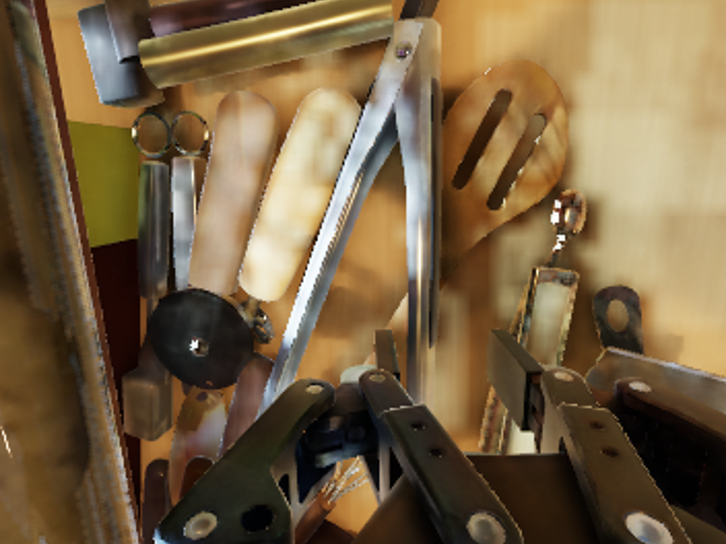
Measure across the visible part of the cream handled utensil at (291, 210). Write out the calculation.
Physical size: about 12.7 cm
Opposite edges: (253, 319), (335, 88)
Size in the image = sqrt((335 - 253)^2 + (319 - 88)^2) = 245 px
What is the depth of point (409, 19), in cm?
15.9
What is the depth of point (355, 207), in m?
0.20
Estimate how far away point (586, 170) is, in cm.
17.5
